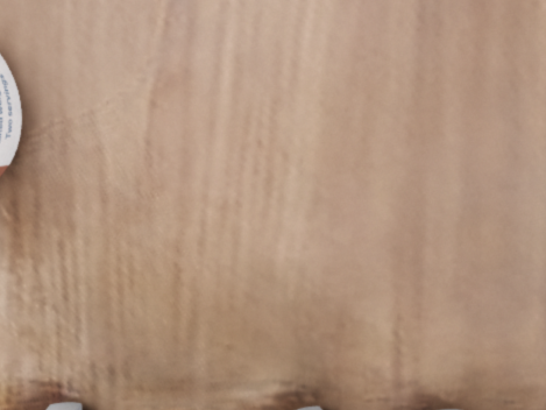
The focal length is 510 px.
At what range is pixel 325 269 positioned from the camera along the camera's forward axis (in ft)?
0.594

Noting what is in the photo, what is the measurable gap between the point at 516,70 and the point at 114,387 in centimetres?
18.4

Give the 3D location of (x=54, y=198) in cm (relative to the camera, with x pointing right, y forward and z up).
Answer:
(-7.6, 19.4, 0.2)

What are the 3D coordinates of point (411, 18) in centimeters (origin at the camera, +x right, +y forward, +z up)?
(4.6, 16.3, 6.1)

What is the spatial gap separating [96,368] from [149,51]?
118 mm

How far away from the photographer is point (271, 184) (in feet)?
0.590

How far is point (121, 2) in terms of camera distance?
179mm

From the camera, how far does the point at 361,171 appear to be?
6.84 inches

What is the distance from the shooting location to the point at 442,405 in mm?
181

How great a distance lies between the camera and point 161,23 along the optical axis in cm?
17.8

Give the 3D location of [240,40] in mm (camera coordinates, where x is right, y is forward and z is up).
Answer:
(-10, 174, 55)

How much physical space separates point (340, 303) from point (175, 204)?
0.225 feet

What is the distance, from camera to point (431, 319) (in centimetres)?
17.7

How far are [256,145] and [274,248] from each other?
0.037 metres

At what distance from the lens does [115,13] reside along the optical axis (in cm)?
18.0

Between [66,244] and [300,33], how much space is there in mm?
112

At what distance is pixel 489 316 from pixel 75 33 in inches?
6.84

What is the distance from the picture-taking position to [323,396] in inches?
7.41
